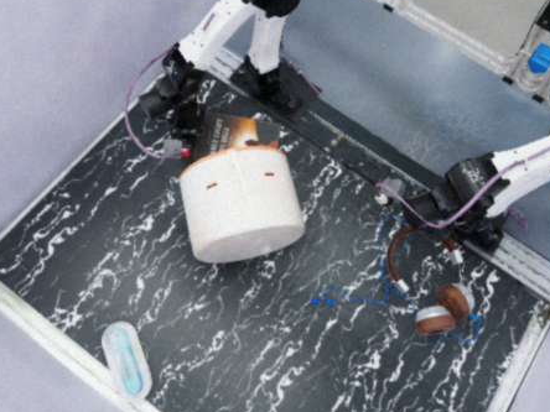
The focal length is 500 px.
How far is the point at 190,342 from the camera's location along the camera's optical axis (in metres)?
1.119

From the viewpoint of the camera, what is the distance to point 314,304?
3.807 ft

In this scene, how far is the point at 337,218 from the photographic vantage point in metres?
1.232

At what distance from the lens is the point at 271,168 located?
1.008m

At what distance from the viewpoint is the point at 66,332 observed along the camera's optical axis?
1.111m

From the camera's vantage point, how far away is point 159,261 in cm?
117.2

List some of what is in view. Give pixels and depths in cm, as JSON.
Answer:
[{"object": "large white drum-shaped container", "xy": [263, 209], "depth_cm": 96.0}, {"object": "brown headphones", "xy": [457, 300], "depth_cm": 99.0}]

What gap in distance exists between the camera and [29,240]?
1170mm

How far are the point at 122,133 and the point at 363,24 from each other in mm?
748

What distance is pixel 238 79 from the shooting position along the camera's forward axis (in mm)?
1332

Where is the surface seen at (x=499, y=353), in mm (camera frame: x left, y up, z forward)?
(-512, -336, 1149)

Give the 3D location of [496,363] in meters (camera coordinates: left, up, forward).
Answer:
(-0.500, -0.355, 1.142)

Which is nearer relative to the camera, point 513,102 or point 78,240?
point 78,240

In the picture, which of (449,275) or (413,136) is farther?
(413,136)

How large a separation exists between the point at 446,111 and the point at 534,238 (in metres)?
0.398

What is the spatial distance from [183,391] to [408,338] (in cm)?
50.5

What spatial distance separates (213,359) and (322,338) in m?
0.243

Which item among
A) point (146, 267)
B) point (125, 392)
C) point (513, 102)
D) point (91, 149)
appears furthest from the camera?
point (513, 102)
